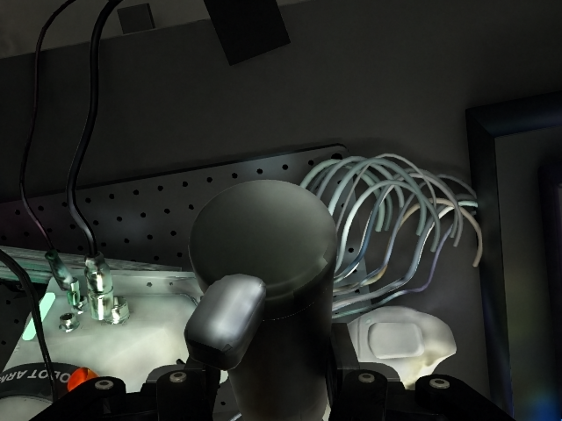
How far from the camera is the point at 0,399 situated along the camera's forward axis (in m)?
0.463

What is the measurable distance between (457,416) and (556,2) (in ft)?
1.523

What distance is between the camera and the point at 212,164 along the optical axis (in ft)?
1.852

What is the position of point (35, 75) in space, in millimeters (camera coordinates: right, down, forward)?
(-226, -124, 520)

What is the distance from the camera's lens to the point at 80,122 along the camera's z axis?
55.4cm

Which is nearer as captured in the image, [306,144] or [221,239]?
[221,239]

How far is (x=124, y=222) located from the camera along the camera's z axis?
1.910 feet

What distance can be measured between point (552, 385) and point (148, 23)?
3.485 ft

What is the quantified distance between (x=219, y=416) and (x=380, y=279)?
27.4 centimetres

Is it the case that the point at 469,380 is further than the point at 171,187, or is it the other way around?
the point at 469,380

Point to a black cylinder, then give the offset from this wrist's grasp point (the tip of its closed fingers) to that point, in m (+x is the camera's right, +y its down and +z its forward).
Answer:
(251, 286), offset (-0.005, -0.030, -0.066)

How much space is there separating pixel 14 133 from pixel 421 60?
400 mm

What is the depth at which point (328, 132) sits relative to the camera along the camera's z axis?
1.797 feet

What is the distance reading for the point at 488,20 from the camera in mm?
499

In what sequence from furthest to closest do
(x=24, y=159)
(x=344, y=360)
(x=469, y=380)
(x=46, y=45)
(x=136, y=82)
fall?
(x=46, y=45), (x=469, y=380), (x=136, y=82), (x=24, y=159), (x=344, y=360)

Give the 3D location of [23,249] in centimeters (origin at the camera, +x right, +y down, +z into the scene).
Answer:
(-27.0, 4.1, 59.3)

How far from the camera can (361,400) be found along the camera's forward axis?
145mm

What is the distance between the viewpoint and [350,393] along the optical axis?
0.149 metres
